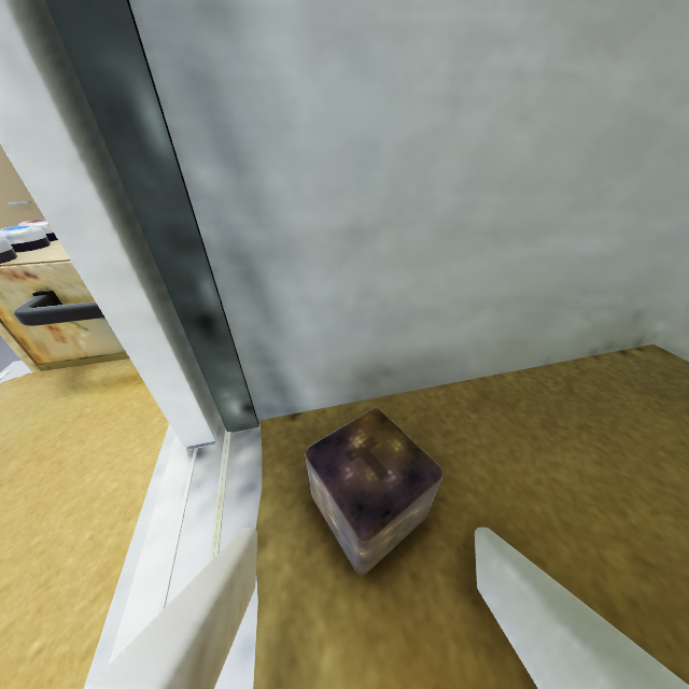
sideways and up-down gripper shift to the dark purple die = Right: 0 cm, then up: 3 cm
fingertips to the spot at 304,272 = 10 cm
the spot at 353,411 fingertip range = 8 cm
